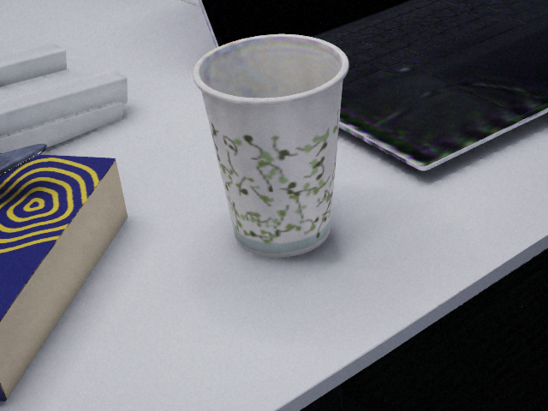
Input: In this photo, does the patterned paper cup at (271, 79) lie less than 50 cm from the point the shot was taken from? Yes or no?
Output: No.
Input: Depth estimate for the point at (526, 1), please. Roughly is fine.
Output: Roughly 97 cm.
Input: Can you estimate how far the patterned paper cup at (271, 79) is from the point at (298, 110)? Roughly is fine.
Output: Roughly 8 cm.
Input: Estimate the real-world distance between the point at (526, 1) and the metal utensil at (29, 151). Roughly is fine.
Output: Roughly 48 cm.
Input: Is the point at (392, 378) less than 100 cm out from the lens? Yes or no?
Output: No.
Input: How far is the point at (436, 165) from where the picture was taken? Roughly is fine.
Output: Roughly 75 cm.
Input: So how far away from us is the metal utensil at (29, 151) in this picture? Roughly is fine.
Output: Roughly 69 cm.
